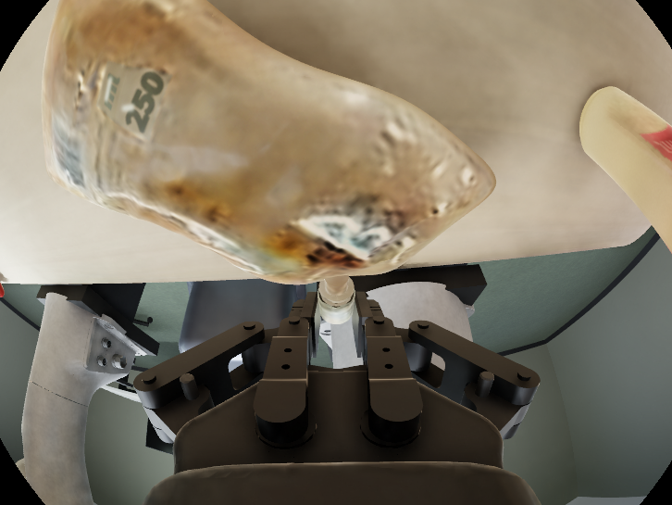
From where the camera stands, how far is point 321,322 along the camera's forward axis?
0.274 metres

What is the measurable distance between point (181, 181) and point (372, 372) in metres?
0.081

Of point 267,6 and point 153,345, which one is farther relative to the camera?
point 153,345

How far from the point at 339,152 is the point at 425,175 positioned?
0.030m

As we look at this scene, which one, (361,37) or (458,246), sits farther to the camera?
(458,246)

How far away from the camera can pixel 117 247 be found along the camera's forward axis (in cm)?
20.5

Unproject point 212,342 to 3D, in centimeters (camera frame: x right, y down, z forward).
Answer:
(-4.7, 3.4, 9.0)

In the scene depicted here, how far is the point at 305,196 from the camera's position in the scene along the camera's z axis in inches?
3.23

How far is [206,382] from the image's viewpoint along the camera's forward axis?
7.7 centimetres

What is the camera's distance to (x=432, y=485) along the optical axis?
0.061 ft

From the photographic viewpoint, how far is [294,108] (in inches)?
2.56

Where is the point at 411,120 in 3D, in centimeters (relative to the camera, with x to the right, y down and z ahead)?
(2.3, -4.0, 7.2)

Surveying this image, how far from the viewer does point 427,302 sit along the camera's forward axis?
0.227 meters

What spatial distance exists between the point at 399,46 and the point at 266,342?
15.1cm

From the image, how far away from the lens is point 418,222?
0.097 meters

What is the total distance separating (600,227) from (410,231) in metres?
0.314
